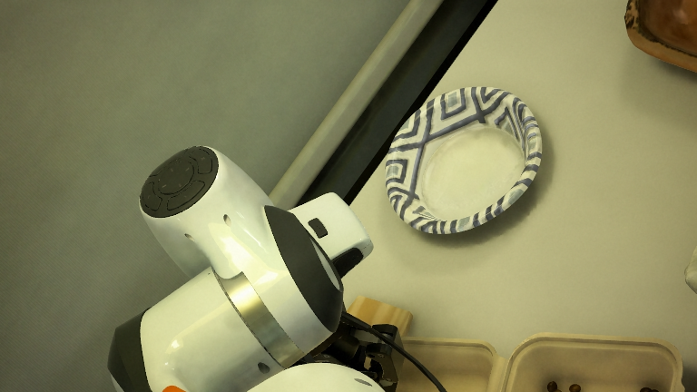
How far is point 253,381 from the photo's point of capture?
1.719 m

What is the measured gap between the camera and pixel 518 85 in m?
2.137

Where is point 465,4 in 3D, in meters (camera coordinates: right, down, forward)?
(0.122, -0.201, 2.430)

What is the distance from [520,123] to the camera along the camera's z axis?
6.810 feet

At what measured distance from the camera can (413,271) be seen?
208.1cm

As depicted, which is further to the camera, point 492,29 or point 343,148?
point 343,148

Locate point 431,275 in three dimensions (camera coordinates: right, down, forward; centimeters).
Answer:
(7.4, 7.1, 207.0)

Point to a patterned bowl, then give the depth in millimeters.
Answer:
(457, 181), 2108 millimeters

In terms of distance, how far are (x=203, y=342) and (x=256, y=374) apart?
0.158ft

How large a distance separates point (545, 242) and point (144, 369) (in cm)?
47.8

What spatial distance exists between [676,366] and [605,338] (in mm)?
66

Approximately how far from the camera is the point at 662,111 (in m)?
2.055

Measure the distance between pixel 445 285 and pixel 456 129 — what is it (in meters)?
0.158

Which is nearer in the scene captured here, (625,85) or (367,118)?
(625,85)

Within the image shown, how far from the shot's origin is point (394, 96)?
94.54 inches

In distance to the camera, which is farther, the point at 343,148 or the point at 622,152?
the point at 343,148

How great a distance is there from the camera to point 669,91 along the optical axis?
206.3cm

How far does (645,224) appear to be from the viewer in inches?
78.84
